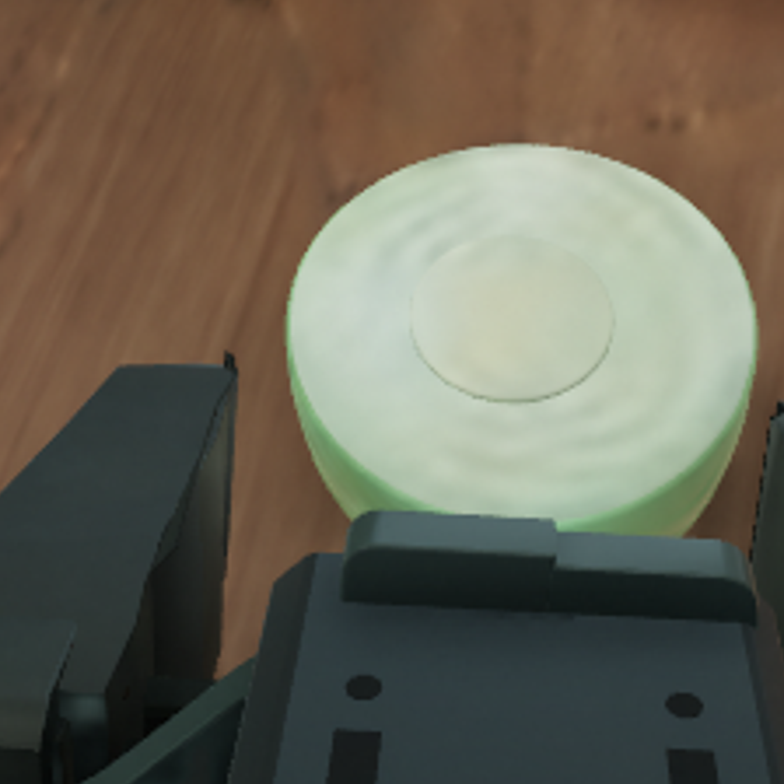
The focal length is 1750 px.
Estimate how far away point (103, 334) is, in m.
0.24
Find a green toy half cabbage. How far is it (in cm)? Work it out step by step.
Pixel: (421, 372)
Opposite edges: (287, 324), (755, 349)
Size in the image = sqrt((755 - 287)**2 + (349 - 324)**2) = 469 px
Actual size ~ 5.0 cm
Depth = focal length * actual size / size in the image = 1750 * 5.0 / 469 = 18.7 cm
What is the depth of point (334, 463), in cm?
18.1
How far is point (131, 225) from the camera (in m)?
0.26
